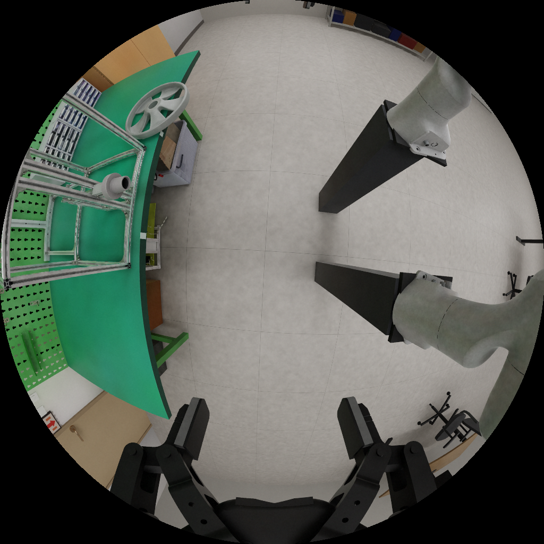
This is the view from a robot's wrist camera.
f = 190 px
**How far away does the gray wheel at (x=155, y=116) sit from the point where this was shot in metres?**
0.43

**Could you estimate how far point (x=266, y=372) is from the camera in metres?**
1.40

**Estimate depth: the tub at (x=173, y=177). I need it in metres.**
1.09

**I'd like the distance from the camera to point (x=232, y=247). I need it in metres.**
1.31

**Could you work out the distance between point (x=168, y=366) and point (x=138, y=341) in metres?**
1.20

**Where along the depth axis is point (x=168, y=366), counting from the camera in metres?**
1.43

